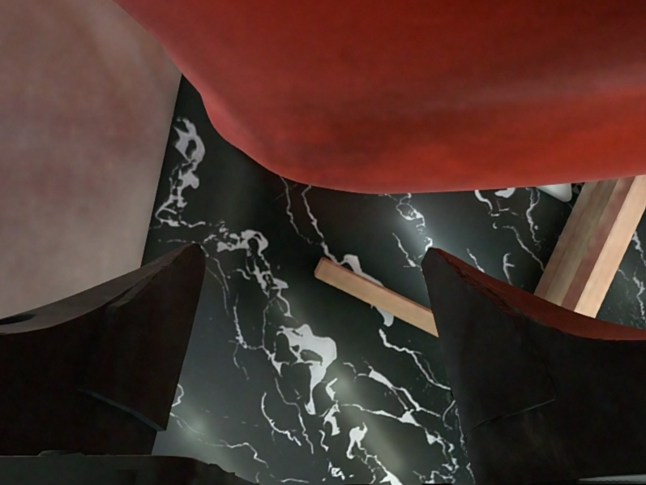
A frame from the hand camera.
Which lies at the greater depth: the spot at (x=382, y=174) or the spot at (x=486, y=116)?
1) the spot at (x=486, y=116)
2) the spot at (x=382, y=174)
2) the spot at (x=382, y=174)
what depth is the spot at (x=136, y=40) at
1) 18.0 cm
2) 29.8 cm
1) 18.0 cm
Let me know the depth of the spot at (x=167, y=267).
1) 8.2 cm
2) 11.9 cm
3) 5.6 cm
2) 11.9 cm
